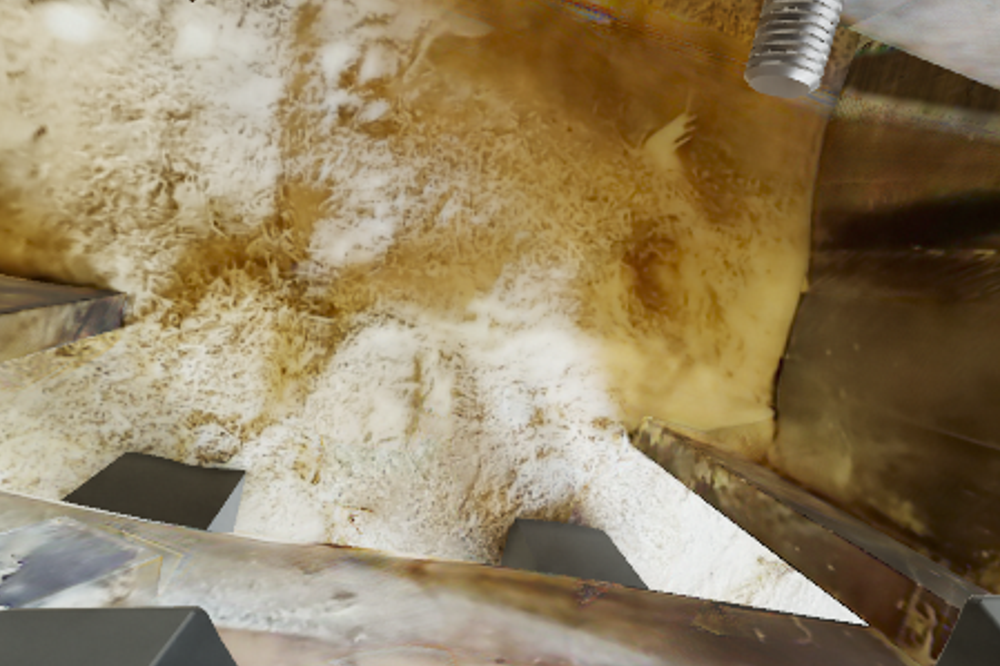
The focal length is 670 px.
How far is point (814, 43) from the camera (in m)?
0.20
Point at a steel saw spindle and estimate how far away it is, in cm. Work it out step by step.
Pixel: (785, 21)
Endpoints: (759, 13), (834, 33)
Size in the image = √((834 - 759)² + (33 - 13)²) = 78 px
Real size ≈ 2.4 cm
Distance from the camera = focal length · real size / size in the image = 670 · 2.4 / 78 = 20.6 cm
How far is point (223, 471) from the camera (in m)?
0.84
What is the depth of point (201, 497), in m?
0.74
